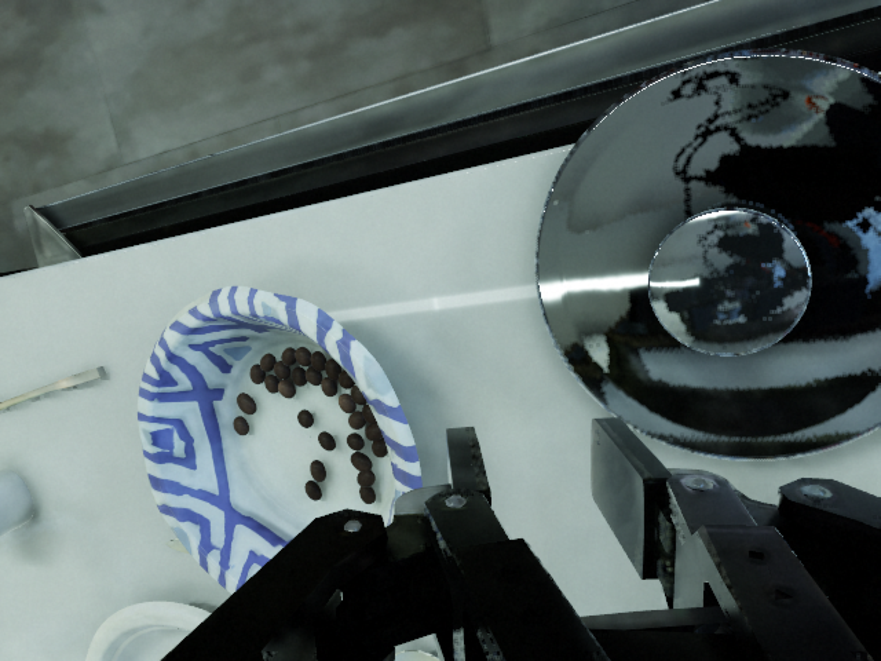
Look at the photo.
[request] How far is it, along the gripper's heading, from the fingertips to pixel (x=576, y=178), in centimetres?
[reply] It's 6.9 centimetres.
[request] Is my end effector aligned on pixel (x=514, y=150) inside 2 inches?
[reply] no
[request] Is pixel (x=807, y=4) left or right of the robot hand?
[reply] Confirmed: right.
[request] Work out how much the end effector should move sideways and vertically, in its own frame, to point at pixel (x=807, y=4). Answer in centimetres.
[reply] Move 11.4 centimetres right and 12.9 centimetres up.
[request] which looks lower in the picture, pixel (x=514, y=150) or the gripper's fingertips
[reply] The gripper's fingertips are lower in the picture.
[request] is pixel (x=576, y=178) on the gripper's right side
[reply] yes
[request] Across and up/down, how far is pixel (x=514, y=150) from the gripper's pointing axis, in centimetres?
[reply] Move 1.8 centimetres right and 8.1 centimetres up.
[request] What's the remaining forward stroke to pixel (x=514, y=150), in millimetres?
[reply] It's 149 millimetres.
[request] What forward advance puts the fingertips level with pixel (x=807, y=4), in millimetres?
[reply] 96 millimetres from the fingertips.
